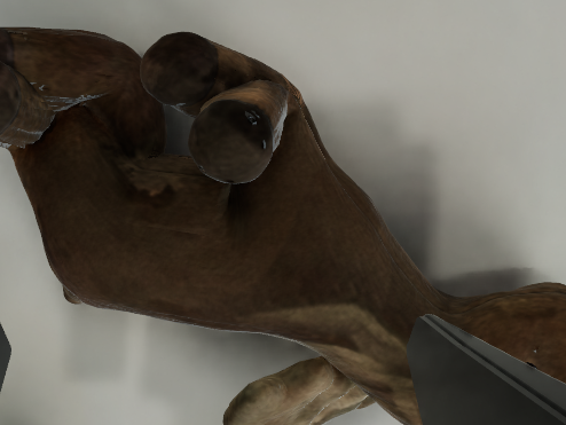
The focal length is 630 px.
### What's the as-the-crow-flies distance from the brown plush toy at pixel column 60, row 112 to the spot at column 296, row 217?
Roughly 86mm

### What's the as-the-crow-flies distance from the spot at column 185, row 26 to the spot at column 268, row 418?
Roughly 141mm

### What's the as-the-crow-flies distance from the spot at column 561, row 147 to the spot at column 164, row 294?
Roughly 159mm

### What's the as-the-crow-flies distance from the spot at column 91, row 198 to the spot at column 347, row 302?
Roughly 81mm

### Is the brown plush toy at pixel column 60, row 112 or the spot at column 561, row 147 the nearer one?
The brown plush toy at pixel column 60, row 112

### Which object has the greater depth, the spot at column 347, row 302 or the spot at column 185, row 26?
The spot at column 185, row 26

### Under 70mm from the camera, the spot at column 296, row 217? (Y/N)
N

